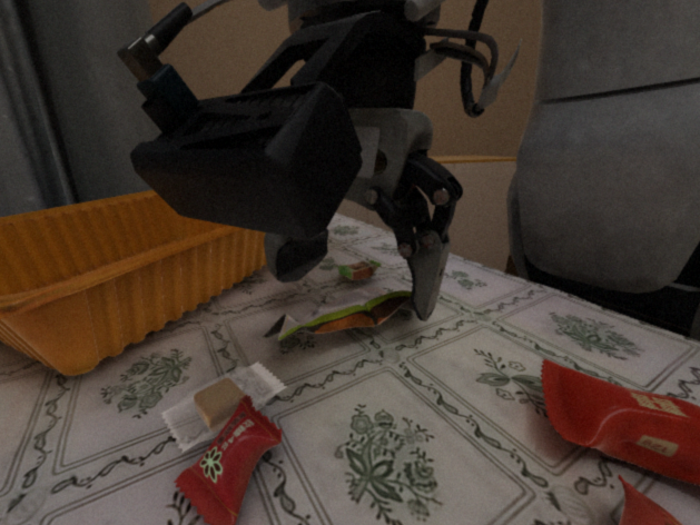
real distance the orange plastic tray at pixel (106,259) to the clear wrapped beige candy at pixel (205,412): 28.1 cm.
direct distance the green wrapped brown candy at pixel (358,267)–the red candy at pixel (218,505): 20.9 cm.
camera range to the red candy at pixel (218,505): 10.8 cm.
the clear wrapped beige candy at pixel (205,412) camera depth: 13.2 cm.
